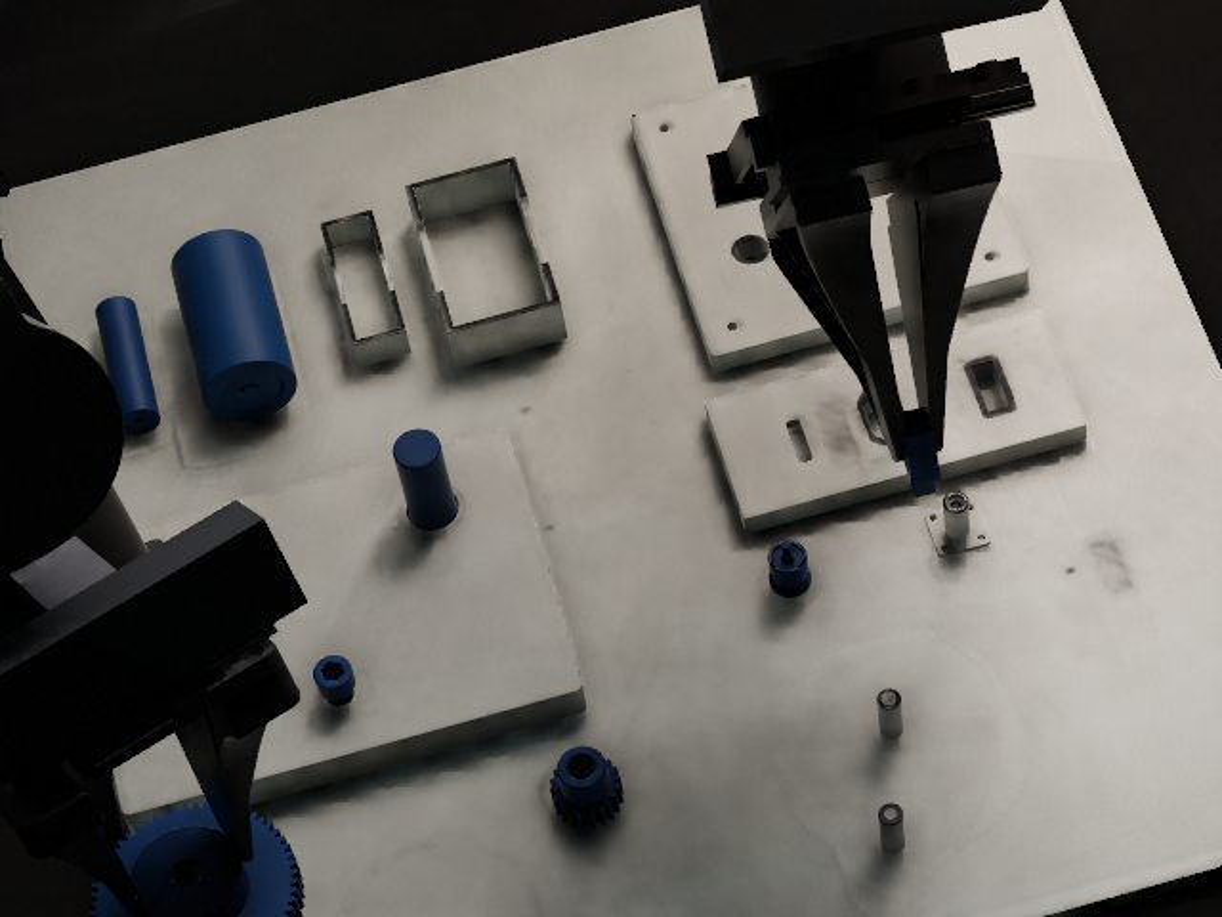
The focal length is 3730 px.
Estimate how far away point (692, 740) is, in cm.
117.5
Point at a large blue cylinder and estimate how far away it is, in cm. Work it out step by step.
Pixel: (235, 285)
Edges: (210, 231), (257, 419)
Apparent span = √((257 - 210)² + (419 - 231)²) = 194 px
Real span ≈ 6.7 cm
Depth = focal length × real span / apparent span = 3730 × 6.7 / 194 = 128.8 cm
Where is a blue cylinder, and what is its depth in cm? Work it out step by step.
Pixel: (421, 449)
Edges: (401, 486), (448, 473)
Apparent span = √((448 - 401)² + (486 - 473)²) = 49 px
Real span ≈ 1.6 cm
Depth = focal length × real span / apparent span = 3730 × 1.6 / 49 = 121.8 cm
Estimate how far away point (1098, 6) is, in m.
1.333
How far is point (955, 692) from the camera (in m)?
1.175
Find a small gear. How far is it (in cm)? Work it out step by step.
Pixel: (596, 784)
Edges: (576, 747), (595, 826)
Apparent span = √((595 - 576)² + (826 - 747)²) = 81 px
Real span ≈ 2.6 cm
Depth = focal length × real span / apparent span = 3730 × 2.6 / 81 = 119.7 cm
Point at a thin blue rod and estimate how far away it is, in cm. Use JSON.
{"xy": [132, 373], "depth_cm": 126.2}
